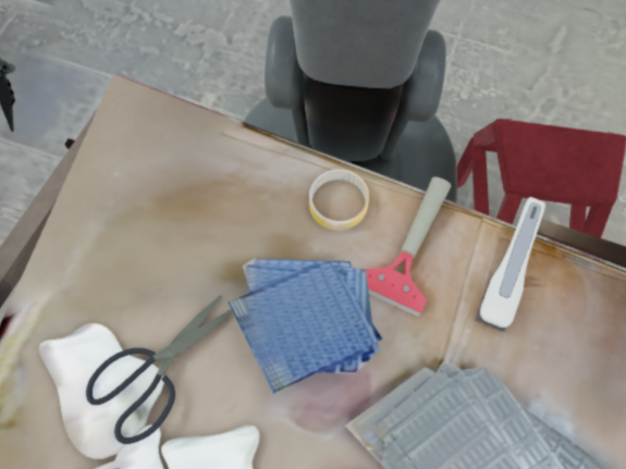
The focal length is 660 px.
the red stool at <564, 167> depth estimate:
1.35 m
greater camera distance (the spot at <604, 220>, the large scissors at <168, 356>):
The spot at <604, 220>
the spot at <377, 168>-the spot at <523, 431> closer to camera:
The spot at <523, 431>
range the red stool at <564, 167> to the large scissors at <168, 356>:
0.92 m
camera range to the spot at <443, 390>:
0.82 m
depth at the spot at <188, 460>:
0.79 m
